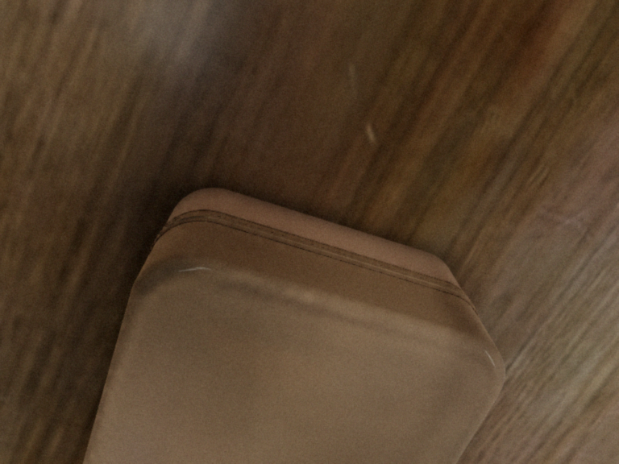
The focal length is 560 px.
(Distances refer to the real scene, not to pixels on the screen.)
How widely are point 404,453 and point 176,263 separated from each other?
7.7 centimetres

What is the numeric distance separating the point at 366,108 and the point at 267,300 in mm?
67

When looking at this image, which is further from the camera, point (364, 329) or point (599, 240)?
point (599, 240)

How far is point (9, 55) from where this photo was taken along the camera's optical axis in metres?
0.15

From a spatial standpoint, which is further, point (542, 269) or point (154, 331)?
point (542, 269)

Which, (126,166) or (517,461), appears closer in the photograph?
(126,166)

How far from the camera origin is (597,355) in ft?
0.64

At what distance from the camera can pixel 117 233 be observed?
172mm

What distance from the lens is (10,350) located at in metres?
0.19

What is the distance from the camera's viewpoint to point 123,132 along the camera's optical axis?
0.525 ft

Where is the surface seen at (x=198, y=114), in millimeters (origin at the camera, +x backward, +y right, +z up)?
(-159, -32, 33)

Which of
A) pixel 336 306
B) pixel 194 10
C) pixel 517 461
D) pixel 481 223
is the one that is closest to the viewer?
pixel 336 306

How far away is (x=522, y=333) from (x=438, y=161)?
70 mm

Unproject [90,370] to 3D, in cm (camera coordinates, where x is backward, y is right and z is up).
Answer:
(-19.2, -7.5, -4.8)

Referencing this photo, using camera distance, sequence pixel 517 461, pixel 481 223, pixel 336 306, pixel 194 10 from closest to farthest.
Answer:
pixel 336 306 < pixel 194 10 < pixel 481 223 < pixel 517 461

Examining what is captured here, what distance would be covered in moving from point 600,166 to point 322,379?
107 mm

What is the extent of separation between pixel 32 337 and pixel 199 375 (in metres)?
0.09

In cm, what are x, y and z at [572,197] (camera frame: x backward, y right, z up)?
(-17.2, 8.1, 1.1)

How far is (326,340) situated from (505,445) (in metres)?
0.12

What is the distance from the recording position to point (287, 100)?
0.518 feet

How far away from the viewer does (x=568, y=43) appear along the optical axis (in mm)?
154

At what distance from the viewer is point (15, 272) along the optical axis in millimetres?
176

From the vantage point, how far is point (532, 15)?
0.15 meters
